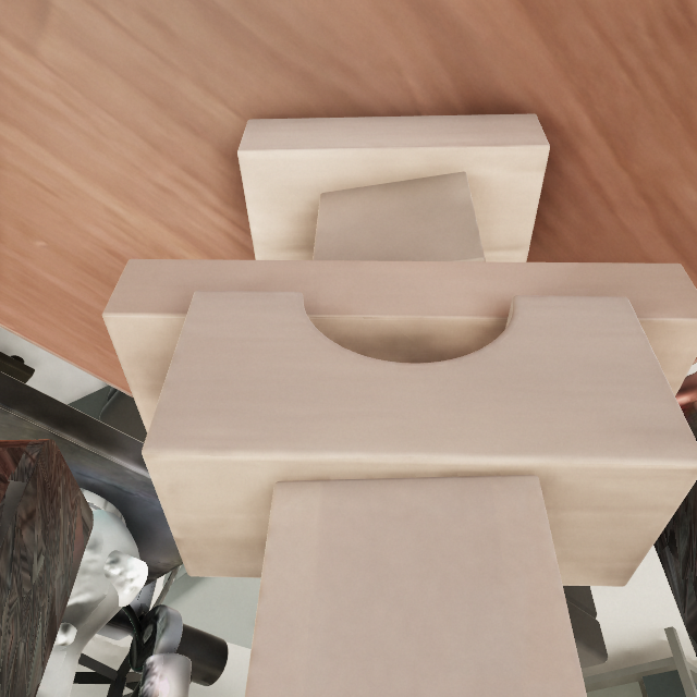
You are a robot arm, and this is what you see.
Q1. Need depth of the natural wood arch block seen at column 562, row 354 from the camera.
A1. 7.7cm.

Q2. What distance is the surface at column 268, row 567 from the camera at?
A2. 6.1cm.

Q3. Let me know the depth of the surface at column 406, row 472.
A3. 6.8cm.

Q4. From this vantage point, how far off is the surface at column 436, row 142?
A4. 12.0cm.

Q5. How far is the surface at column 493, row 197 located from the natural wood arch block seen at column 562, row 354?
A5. 5.8cm.

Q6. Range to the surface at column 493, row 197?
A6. 12.6cm.

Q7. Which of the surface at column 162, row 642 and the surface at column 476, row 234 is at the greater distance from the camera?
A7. The surface at column 162, row 642.

